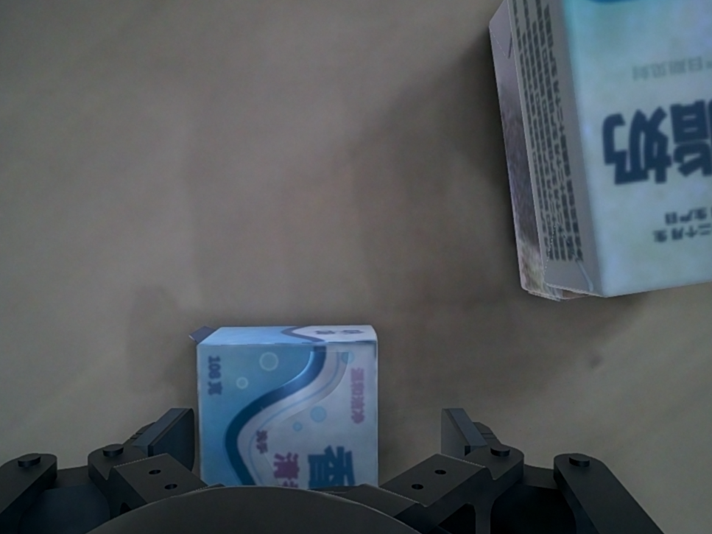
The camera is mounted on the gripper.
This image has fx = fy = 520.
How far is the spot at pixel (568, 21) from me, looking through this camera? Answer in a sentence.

It's 12.7 cm away.

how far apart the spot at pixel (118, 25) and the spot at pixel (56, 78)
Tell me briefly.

Straight line: 3.1 cm.

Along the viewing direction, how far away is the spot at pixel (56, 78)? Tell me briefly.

20.1 cm or so.

